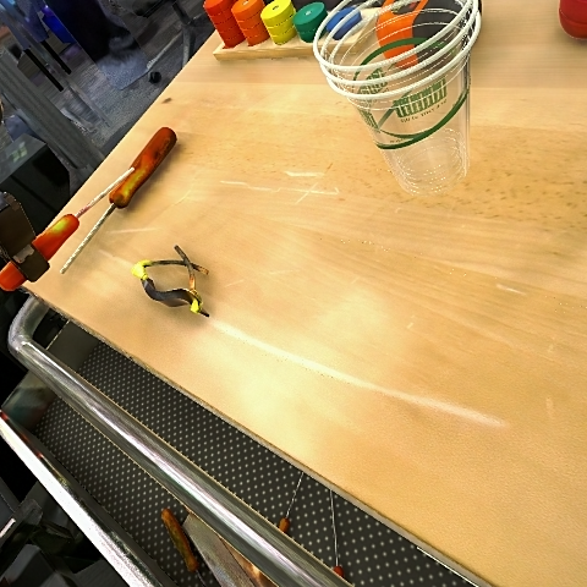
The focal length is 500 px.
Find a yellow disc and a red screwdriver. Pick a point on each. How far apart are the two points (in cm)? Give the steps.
Yellow disc: pixel (281, 15), depth ~ 54.8 cm
Red screwdriver: pixel (67, 228), depth ~ 44.4 cm
Difference in the image plane ~ 31.2 cm
Depth difference = 54.8 - 44.4 = 10.4 cm
Distance = sqrt(difference in the image plane**2 + depth difference**2) = sqrt(31.2**2 + 10.4**2) = 32.9 cm
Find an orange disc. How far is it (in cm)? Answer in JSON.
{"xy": [243, 11], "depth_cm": 56.7}
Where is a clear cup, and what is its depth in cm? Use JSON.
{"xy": [438, 154], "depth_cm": 33.2}
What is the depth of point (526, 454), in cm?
25.4
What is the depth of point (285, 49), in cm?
56.4
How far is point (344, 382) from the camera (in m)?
0.32
